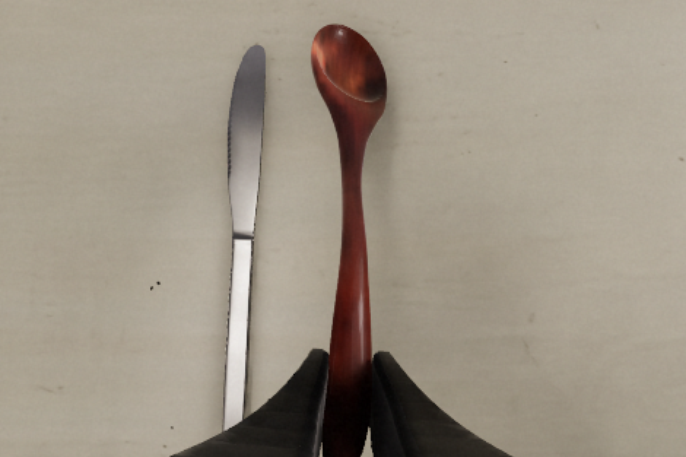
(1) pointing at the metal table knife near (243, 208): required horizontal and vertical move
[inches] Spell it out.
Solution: Left: two inches, up: two inches
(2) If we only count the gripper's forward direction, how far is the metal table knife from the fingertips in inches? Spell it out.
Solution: Three inches
